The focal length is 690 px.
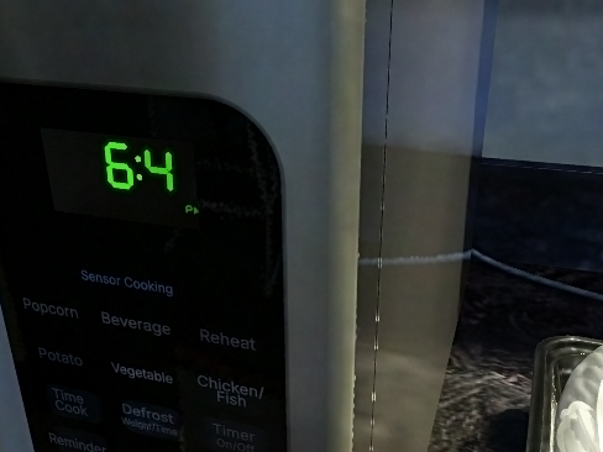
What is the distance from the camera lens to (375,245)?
0.571ft

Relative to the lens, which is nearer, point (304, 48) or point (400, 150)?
point (304, 48)

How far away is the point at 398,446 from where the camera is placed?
279 mm

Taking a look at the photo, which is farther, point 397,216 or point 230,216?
point 397,216

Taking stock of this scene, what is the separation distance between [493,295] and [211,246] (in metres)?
0.535

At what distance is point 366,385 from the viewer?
0.616 ft

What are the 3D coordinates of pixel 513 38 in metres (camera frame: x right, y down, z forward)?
(0.199, -0.176, 0.649)

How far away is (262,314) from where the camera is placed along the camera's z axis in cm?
16.5

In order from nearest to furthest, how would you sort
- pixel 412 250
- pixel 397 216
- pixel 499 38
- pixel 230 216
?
pixel 230 216, pixel 397 216, pixel 412 250, pixel 499 38

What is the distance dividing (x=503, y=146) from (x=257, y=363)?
573 millimetres

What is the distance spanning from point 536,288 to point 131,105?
0.583 metres

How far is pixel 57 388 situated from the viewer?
7.82 inches

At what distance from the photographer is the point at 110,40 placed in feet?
0.481

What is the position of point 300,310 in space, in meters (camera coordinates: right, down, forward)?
(0.000, 0.019, 0.158)

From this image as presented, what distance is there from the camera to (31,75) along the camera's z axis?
0.513ft

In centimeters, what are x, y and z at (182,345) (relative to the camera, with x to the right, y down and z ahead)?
(-3.1, 3.1, 17.7)

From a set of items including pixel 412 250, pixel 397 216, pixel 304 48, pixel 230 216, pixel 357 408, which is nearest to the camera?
pixel 304 48

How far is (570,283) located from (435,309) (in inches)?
14.55

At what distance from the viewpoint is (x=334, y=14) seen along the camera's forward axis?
13.0 cm

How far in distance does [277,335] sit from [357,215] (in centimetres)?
3.7

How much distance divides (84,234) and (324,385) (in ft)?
0.229

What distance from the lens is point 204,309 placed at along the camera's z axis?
6.69 inches
